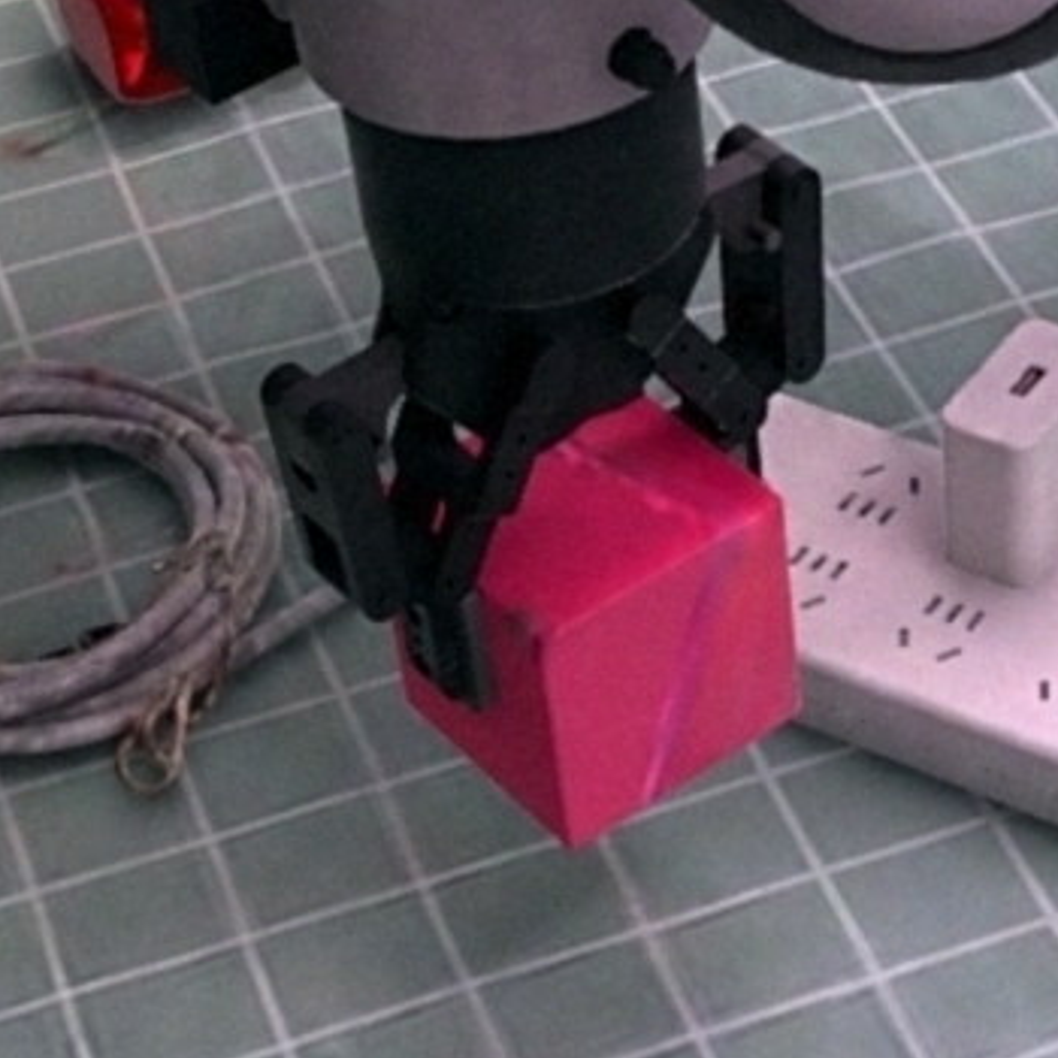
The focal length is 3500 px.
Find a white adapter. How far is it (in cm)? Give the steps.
Position in the image: (1047, 430)
Opposite edges: (1026, 320), (1026, 589)
Size in the image = 589 - 320 = 269 px
Actual size ~ 7.2 cm
Depth = focal length * actual size / size in the image = 3500 * 7.2 / 269 = 93.7 cm
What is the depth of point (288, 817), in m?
0.943
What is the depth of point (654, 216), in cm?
72.6
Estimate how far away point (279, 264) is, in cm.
111.8
